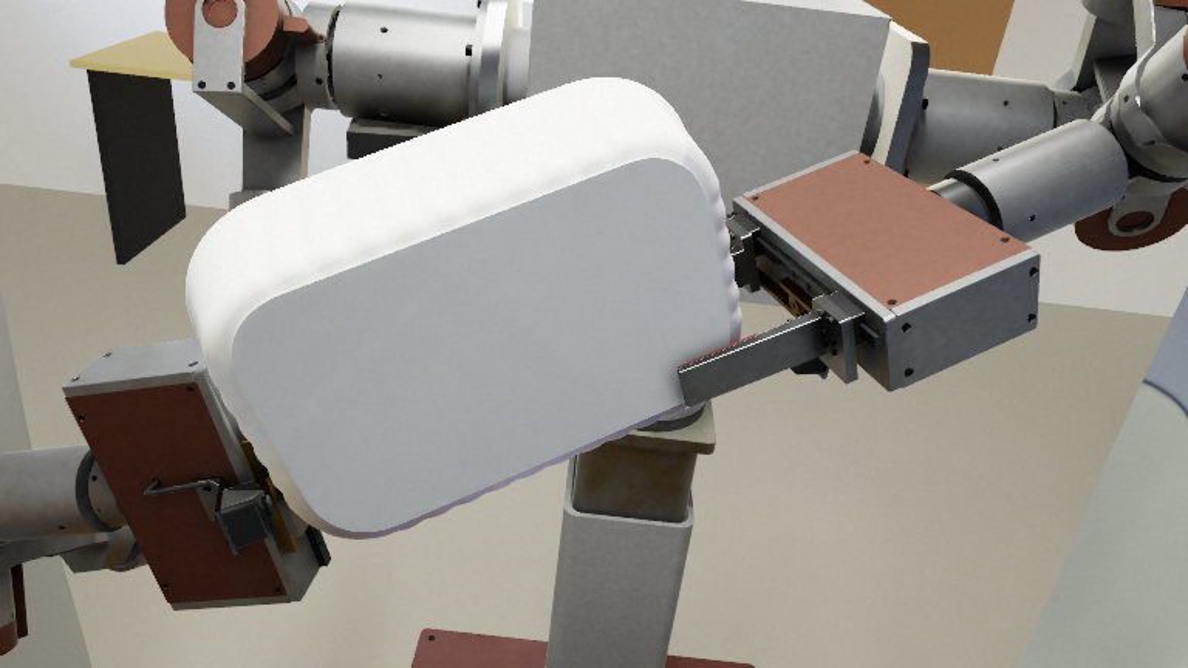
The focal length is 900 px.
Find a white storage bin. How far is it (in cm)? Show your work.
Pixel: (469, 336)
Opposite edges: (224, 403), (725, 215)
Size in pixels = sqrt((725 - 224)**2 + (403 - 215)**2) = 535 px
Real size ~ 22.5 cm
Depth = focal length * real size / size in pixels = 900 * 22.5 / 535 = 37.9 cm
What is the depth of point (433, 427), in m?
0.40
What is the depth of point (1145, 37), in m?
0.48
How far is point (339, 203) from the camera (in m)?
0.37
